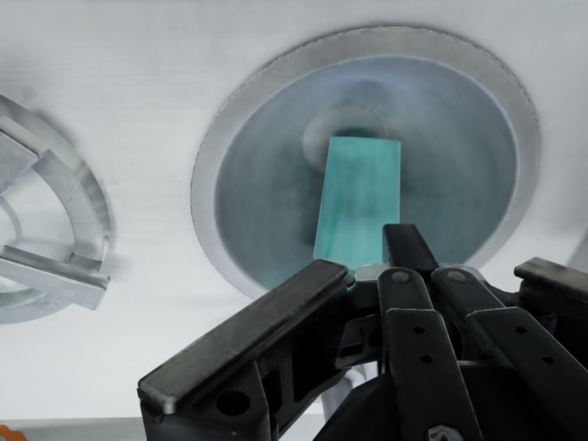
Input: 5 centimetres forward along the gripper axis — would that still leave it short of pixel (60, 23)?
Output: nope
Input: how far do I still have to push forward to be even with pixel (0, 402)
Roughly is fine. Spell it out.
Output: eight centimetres
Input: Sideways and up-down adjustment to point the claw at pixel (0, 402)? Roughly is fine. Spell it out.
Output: twenty-three centimetres left and fifteen centimetres down
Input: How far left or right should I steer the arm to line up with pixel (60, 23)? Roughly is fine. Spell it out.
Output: twelve centimetres left
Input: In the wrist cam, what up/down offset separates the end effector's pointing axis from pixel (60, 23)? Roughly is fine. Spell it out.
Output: seven centimetres up
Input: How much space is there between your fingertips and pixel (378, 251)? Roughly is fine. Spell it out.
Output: seven centimetres
